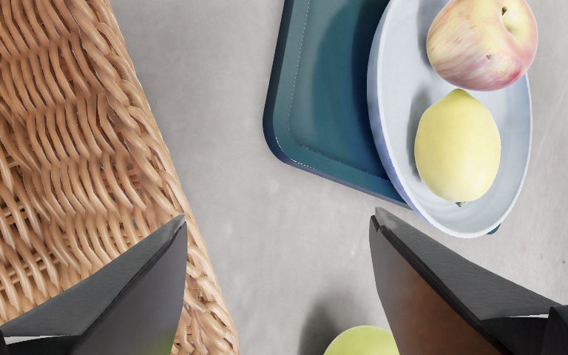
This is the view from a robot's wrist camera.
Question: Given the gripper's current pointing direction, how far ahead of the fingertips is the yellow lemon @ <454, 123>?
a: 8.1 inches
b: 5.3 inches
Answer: a

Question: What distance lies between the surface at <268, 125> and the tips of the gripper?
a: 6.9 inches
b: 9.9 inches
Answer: a

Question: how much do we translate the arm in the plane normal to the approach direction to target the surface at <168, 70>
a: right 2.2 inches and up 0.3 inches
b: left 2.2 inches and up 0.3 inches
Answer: b

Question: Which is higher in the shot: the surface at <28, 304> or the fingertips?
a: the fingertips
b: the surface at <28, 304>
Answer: a

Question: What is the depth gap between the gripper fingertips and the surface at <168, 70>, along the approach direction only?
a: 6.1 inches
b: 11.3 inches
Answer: a

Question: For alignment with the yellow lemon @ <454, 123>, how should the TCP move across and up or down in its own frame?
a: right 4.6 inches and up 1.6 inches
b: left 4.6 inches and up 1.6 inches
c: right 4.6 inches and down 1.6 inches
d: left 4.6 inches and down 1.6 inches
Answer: c

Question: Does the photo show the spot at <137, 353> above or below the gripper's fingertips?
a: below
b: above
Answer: a

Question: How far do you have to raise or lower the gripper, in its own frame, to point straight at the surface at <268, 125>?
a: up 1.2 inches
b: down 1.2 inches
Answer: b

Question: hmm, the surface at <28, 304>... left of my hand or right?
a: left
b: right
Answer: a

